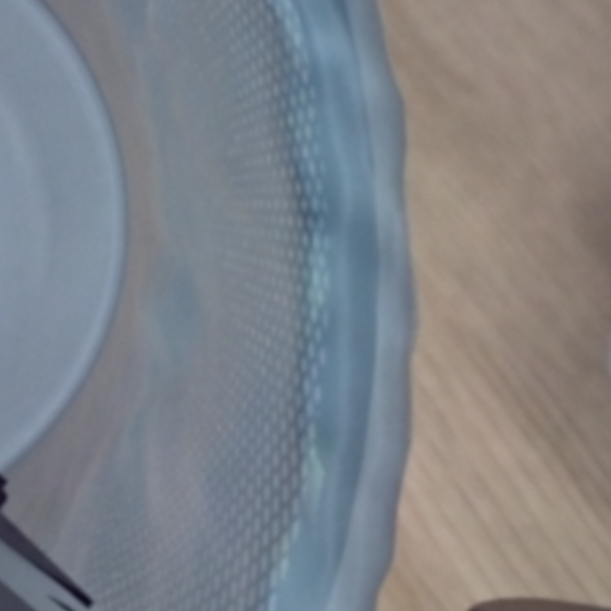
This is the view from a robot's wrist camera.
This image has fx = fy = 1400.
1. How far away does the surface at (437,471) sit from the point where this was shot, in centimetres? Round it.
Approximately 42 cm.
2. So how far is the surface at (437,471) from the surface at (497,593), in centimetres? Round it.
Approximately 4 cm.
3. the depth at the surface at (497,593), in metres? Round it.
Approximately 0.42 m.
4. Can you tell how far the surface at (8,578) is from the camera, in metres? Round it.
Approximately 0.05 m.
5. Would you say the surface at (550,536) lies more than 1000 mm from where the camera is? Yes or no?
No.
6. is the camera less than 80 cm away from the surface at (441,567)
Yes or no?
Yes.
